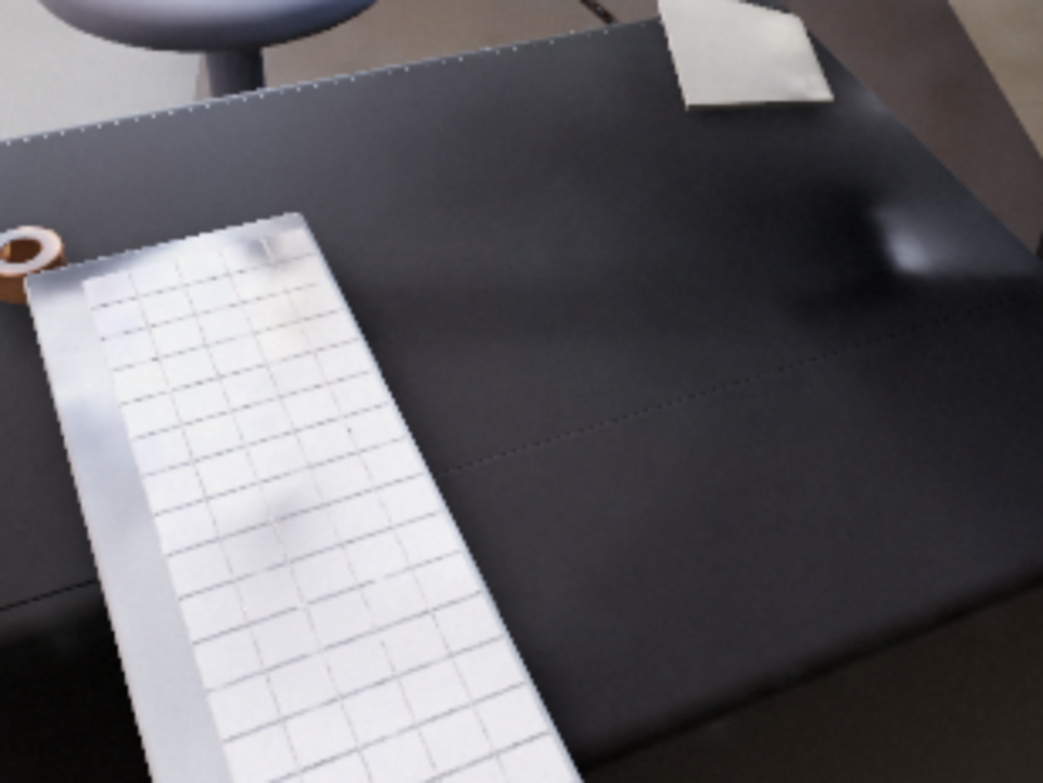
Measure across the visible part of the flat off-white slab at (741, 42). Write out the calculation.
True size ≈ 8.1 cm
Edge pixels: (668, 45), (809, 40)
Size in pixels = √((809 - 668)² + (45 - 40)²) = 141 px
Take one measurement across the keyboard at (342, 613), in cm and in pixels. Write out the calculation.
True size ≈ 11.5 cm
Edge pixels: (125, 670), (481, 578)
Size in pixels = √((481 - 125)² + (670 - 578)²) = 368 px
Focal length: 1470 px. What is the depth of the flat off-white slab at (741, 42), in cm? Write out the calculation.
Depth = focal length · true size / size in pixels = 1470 · 8.1 / 141 = 84.4 cm
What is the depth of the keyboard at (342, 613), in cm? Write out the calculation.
Depth = focal length · true size / size in pixels = 1470 · 11.5 / 368 = 45.9 cm
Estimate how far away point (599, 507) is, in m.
0.56
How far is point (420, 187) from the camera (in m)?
0.70
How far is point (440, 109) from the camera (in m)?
0.76
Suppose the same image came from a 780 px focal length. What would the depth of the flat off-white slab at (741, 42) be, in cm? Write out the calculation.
Depth = focal length · true size / size in pixels = 780 · 8.1 / 141 = 44.8 cm
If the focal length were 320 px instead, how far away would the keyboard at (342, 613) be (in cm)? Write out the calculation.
Depth = focal length · true size / size in pixels = 320 · 11.5 / 368 = 10.0 cm
